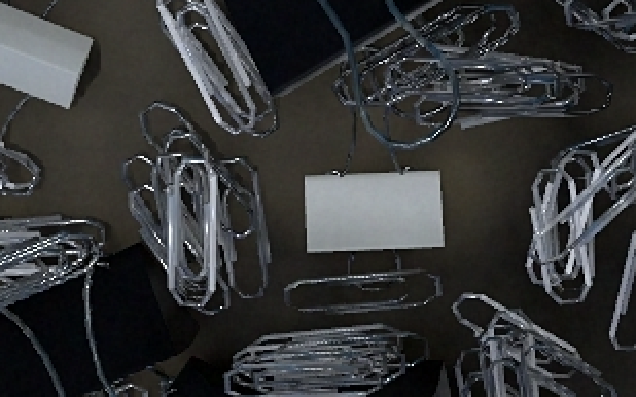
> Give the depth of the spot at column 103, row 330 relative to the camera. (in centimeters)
17.2 cm.
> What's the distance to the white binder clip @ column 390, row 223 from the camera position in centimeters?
16.6 cm.
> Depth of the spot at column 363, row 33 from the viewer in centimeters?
14.6 cm.
